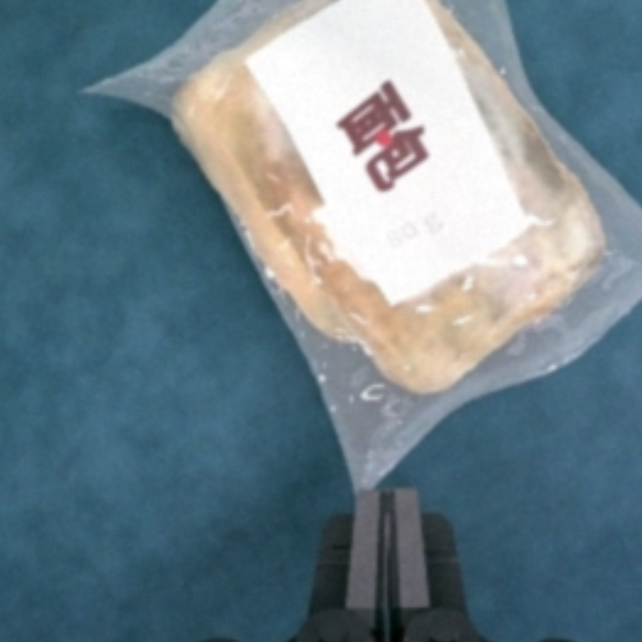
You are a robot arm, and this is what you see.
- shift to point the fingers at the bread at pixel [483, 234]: right: 2 cm / up: 6 cm
